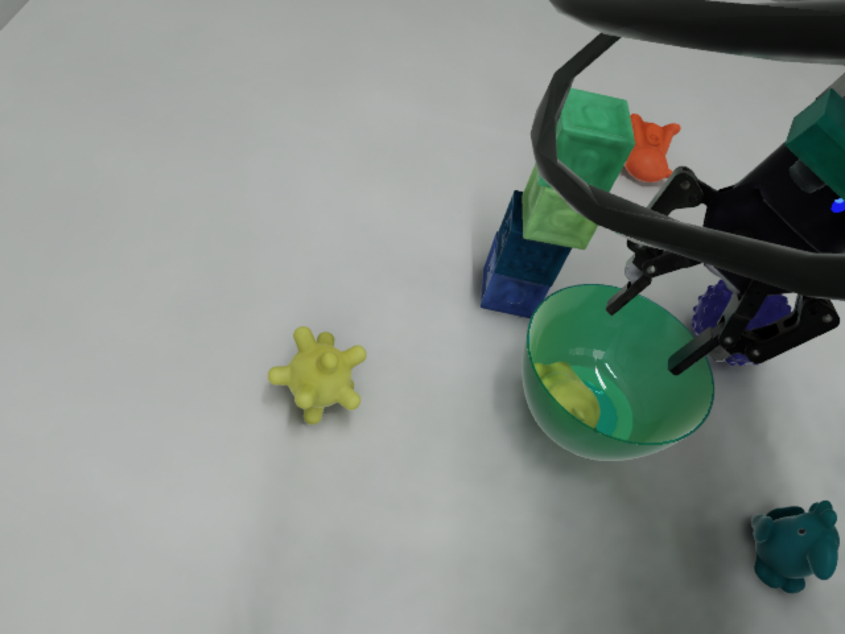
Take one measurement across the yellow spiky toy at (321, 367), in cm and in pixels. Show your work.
Real size ≈ 6.2 cm
Opposite edges: (303, 412), (334, 339)
Size in pixels = √((334 - 303)² + (412 - 339)²) = 79 px
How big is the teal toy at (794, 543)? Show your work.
Real size ≈ 6.2 cm
Opposite edges: (790, 506), (801, 590)
Size in pixels = √((801 - 790)² + (590 - 506)²) = 85 px
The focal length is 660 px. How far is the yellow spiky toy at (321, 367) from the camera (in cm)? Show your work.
Depth = focal length · real size / size in pixels = 660 · 6.2 / 79 = 51.8 cm
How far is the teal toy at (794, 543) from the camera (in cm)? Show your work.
Depth = focal length · real size / size in pixels = 660 · 6.2 / 85 = 48.1 cm
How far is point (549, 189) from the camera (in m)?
0.502
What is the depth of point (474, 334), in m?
0.610
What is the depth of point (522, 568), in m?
0.484
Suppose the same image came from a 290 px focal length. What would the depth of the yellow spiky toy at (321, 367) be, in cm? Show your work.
Depth = focal length · real size / size in pixels = 290 · 6.2 / 79 = 22.8 cm
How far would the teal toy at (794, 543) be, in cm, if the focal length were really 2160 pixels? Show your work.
Depth = focal length · real size / size in pixels = 2160 · 6.2 / 85 = 157.6 cm
